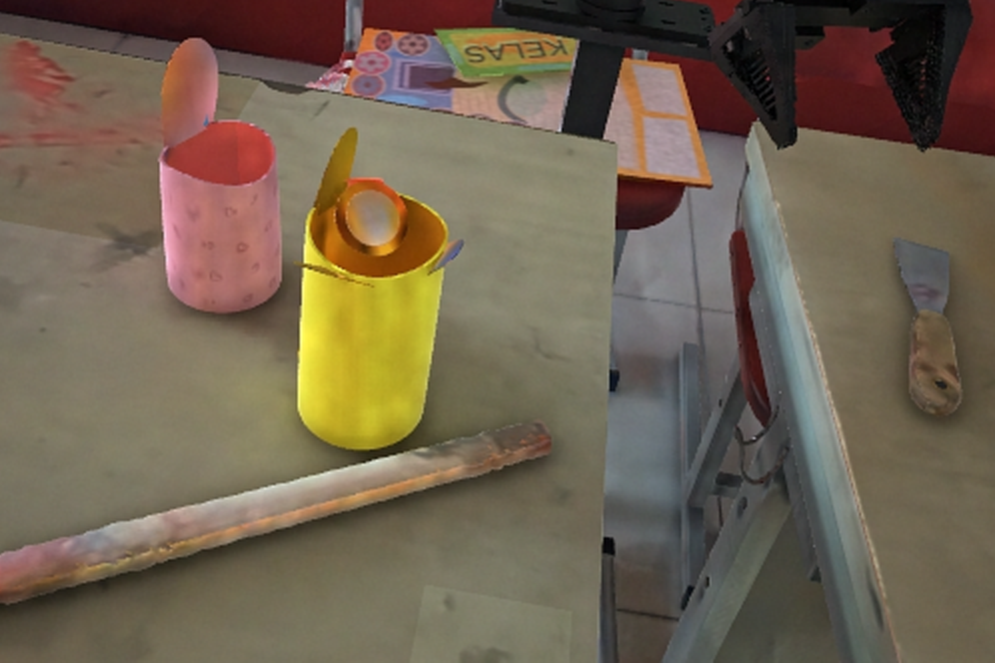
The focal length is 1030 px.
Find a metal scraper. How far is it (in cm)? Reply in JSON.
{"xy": [926, 366], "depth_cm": 62.0}
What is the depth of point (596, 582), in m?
0.49
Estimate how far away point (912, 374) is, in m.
0.62
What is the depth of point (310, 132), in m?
0.77
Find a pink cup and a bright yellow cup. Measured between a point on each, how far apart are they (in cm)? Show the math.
Pink cup: at (220, 232), depth ~ 56.2 cm
Bright yellow cup: at (394, 300), depth ~ 47.0 cm
Gap in the image plane ~ 10.8 cm
Depth gap = 56.2 - 47.0 = 9.2 cm
Total distance = sqrt(gap in the image plane**2 + depth gap**2) = sqrt(10.8**2 + 9.2**2) = 14.2 cm
